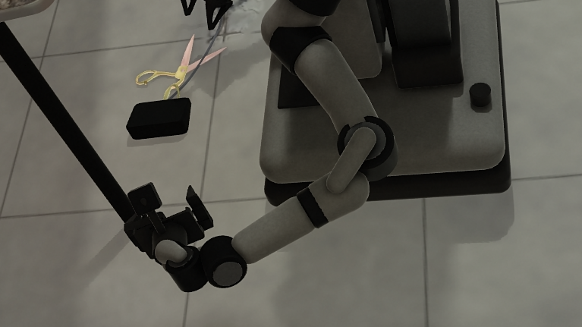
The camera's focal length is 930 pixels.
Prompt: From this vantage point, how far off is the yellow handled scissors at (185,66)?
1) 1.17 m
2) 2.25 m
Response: 2)

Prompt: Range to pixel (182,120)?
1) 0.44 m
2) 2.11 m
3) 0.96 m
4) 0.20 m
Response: 2)

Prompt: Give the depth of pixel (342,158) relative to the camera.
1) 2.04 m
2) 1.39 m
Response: 2)

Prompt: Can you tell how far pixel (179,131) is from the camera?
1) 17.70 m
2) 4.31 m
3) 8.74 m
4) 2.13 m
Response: 4)

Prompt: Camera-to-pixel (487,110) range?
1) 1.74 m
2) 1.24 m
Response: 1)

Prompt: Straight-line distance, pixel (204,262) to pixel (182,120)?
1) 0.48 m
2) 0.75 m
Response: 2)

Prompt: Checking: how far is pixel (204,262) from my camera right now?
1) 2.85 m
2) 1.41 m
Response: 2)

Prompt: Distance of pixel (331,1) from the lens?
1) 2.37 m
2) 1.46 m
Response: 2)

